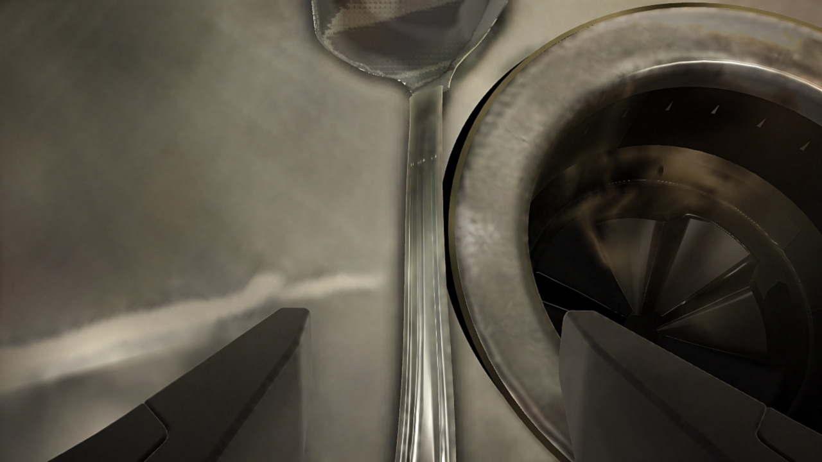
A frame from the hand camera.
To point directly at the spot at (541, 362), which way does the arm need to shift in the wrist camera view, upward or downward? Down
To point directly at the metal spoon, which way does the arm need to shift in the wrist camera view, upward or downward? Up
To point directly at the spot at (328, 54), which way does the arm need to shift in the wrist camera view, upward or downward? Up
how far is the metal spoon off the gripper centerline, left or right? Right by 0.4 cm
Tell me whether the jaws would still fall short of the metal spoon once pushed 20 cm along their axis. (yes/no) No
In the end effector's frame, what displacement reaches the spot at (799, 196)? Right by 9.8 cm; down by 1.1 cm; forward by 9.2 cm
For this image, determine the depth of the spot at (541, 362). 15.1 cm
